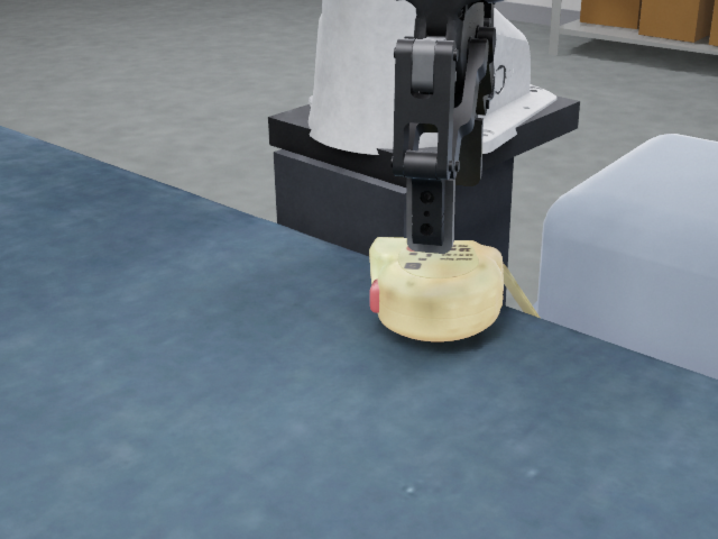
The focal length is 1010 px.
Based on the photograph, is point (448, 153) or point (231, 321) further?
point (231, 321)

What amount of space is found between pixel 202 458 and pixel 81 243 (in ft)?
0.85

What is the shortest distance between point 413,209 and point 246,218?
0.25 m

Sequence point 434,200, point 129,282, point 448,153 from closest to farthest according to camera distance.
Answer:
point 448,153
point 434,200
point 129,282

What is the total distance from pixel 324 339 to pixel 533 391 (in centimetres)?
11.7

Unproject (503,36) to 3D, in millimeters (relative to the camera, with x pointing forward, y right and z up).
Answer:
(789, 113, 183)

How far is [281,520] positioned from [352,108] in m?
0.41

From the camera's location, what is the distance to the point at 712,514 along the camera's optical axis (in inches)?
16.09

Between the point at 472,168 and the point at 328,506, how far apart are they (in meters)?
0.22

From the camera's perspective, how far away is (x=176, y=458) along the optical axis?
17.63 inches

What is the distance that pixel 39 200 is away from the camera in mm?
727

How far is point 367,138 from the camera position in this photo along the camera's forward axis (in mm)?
752

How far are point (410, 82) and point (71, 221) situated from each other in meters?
0.35

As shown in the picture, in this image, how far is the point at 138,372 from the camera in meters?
0.51

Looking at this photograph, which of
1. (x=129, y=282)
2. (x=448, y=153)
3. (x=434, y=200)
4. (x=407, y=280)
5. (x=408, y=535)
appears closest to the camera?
(x=408, y=535)

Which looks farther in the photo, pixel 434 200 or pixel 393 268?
pixel 393 268

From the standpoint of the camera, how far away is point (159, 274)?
615 millimetres

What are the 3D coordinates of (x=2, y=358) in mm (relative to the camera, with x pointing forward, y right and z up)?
(528, -187, -47)

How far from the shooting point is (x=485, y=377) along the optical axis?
0.50 meters

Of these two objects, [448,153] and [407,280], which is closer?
[448,153]

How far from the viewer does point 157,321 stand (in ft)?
1.84

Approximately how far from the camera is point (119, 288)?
0.60m

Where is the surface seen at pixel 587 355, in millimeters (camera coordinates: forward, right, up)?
(522, 119, -45)
